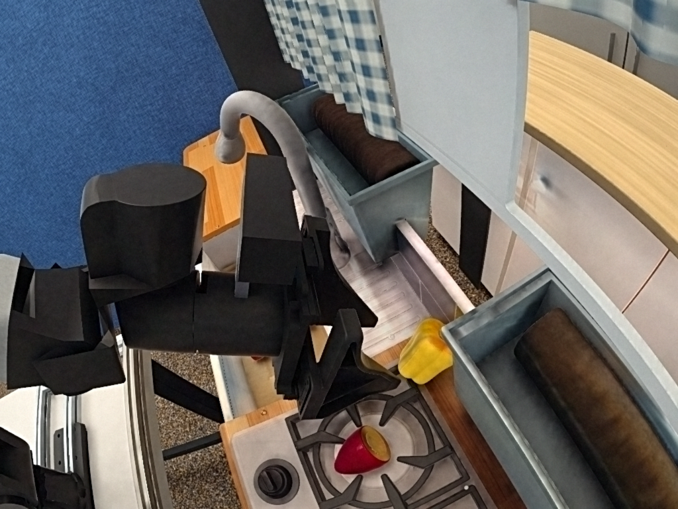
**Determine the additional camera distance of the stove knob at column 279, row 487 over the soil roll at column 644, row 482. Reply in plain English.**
0.161 meters farther.

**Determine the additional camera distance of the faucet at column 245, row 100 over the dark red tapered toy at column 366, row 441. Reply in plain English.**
0.049 meters farther.

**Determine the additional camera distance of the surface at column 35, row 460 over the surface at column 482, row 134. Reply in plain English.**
0.149 meters farther.

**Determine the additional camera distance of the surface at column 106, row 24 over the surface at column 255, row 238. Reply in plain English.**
0.397 meters farther.

